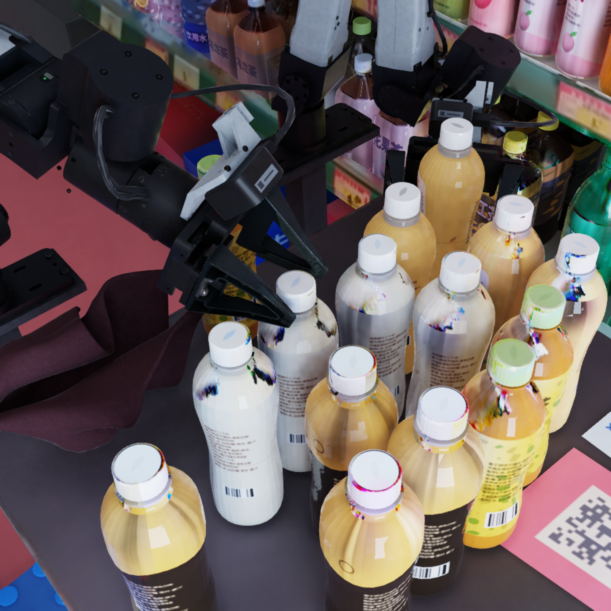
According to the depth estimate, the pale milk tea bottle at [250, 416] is 607 millimeters from the camera.
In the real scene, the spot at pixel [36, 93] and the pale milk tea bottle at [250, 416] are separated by 286 millimeters, point to point.
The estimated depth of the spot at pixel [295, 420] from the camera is 702 millimeters.
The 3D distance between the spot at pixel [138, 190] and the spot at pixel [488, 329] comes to 295 millimeters.
